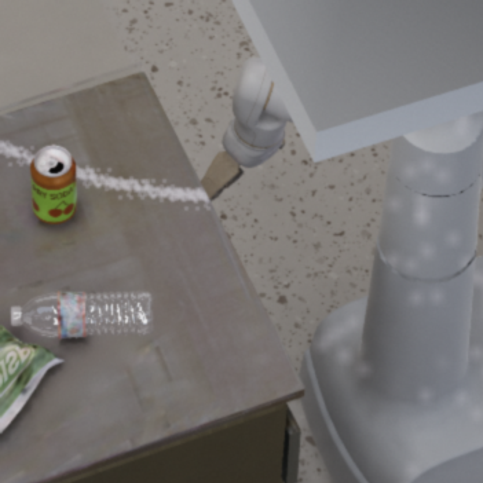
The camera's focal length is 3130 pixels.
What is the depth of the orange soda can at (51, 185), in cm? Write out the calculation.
Physical span ≈ 6.4 cm
Edges: (31, 185), (76, 185)
Span in the image = 76 - 31 = 45 px
Distance from the camera = focal length × physical span / span in the image = 3130 × 6.4 / 45 = 445.2 cm
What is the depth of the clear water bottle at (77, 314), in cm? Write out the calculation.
Physical span ≈ 18.7 cm
Edges: (20, 317), (152, 311)
Span in the image = √((152 - 20)² + (317 - 311)²) = 132 px
Distance from the camera = focal length × physical span / span in the image = 3130 × 18.7 / 132 = 443.4 cm
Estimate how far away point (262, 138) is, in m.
4.875
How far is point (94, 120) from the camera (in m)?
4.680
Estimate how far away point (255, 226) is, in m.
5.648
